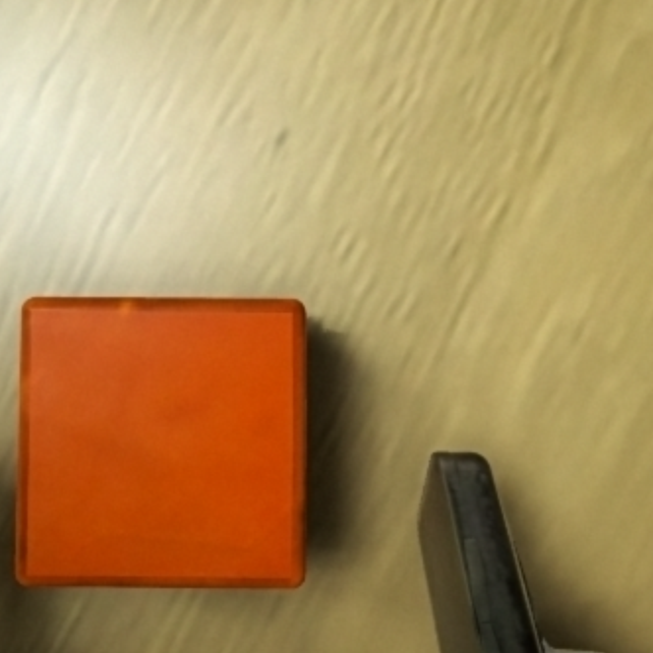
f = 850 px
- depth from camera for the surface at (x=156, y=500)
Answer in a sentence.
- Its depth is about 11.4 centimetres.
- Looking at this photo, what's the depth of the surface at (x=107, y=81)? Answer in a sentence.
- I'd say 15.2 centimetres.
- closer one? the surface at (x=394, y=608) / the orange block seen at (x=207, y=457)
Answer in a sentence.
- The orange block seen at (x=207, y=457) is the nearer one.
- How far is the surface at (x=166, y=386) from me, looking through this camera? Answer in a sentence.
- The depth is 11.4 centimetres.
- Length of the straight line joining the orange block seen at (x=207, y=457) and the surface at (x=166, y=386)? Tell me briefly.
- Straight line: 1.1 centimetres.
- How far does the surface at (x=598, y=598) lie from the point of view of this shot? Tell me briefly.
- Estimated at 16.0 centimetres.
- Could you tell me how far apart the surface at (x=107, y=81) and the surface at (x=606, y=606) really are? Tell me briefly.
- Estimated: 13.1 centimetres.
